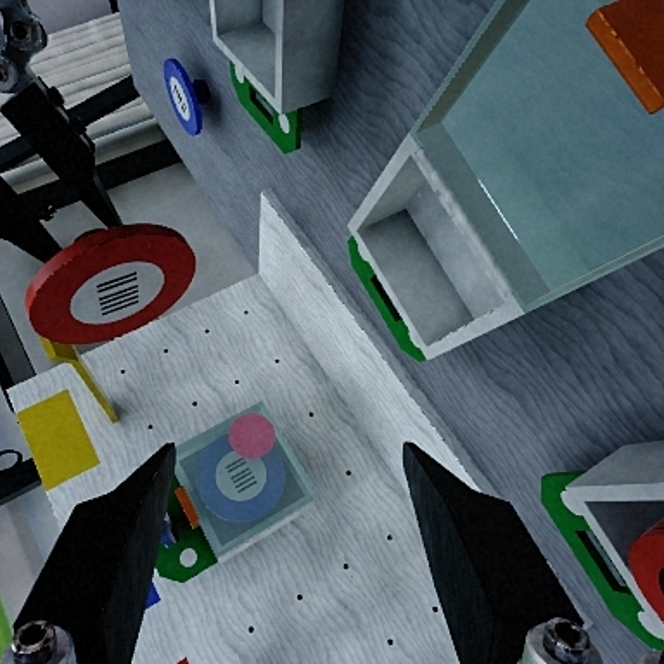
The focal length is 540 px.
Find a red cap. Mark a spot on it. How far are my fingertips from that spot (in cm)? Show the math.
Where the fingertips would meet: pixel (289, 452), depth ~ 13.9 cm
Red cap: pixel (101, 282), depth ~ 17.9 cm
Forward = object depth - fingertip depth = 17.9 - 13.9 = 4.0 cm
Right of the fingertips ~ -6.1 cm
Down from the fingertips ~ -4.7 cm
Straight-line distance = sqrt(forward**2 + right**2 + down**2) = sqrt(4.0**2 + (-6.1)**2 + (-4.7)**2) = 8.7 cm
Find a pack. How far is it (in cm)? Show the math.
Pixel: (229, 472)
Edge pixels: (183, 443), (246, 547)
Size in pixels = sqrt((246 - 183)**2 + (547 - 443)**2) = 122 px
Real size ~ 8.2 cm
Depth = focal length * real size / size in pixels = 540 * 8.2 / 122 = 36.3 cm
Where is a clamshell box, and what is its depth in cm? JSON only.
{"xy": [298, 54], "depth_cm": 25.4}
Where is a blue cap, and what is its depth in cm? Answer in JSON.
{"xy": [185, 92], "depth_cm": 42.2}
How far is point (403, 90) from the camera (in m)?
0.237
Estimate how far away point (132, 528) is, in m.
0.095
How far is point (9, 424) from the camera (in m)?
1.061
